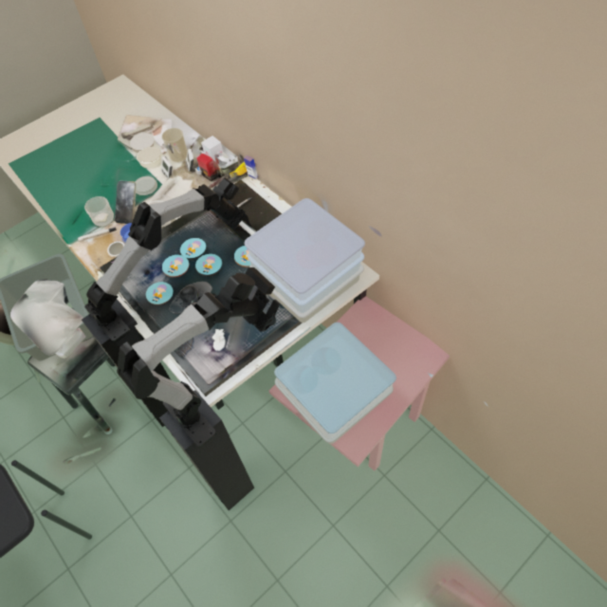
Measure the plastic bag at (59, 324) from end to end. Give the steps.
True size ≈ 29.3 cm
Edge pixels: (26, 291), (79, 344)
Apparent size = √((79 - 26)² + (344 - 291)²) = 75 px
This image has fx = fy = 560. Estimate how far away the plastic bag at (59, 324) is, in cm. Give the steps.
Distance = focal length · true size / apparent size = 560 · 29.3 / 75 = 218.8 cm
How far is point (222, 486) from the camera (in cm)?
209.1
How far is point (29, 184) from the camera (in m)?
2.38
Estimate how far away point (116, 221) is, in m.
2.23
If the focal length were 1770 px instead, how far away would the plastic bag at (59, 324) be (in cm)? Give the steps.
Distance = focal length · true size / apparent size = 1770 · 29.3 / 75 = 691.5 cm
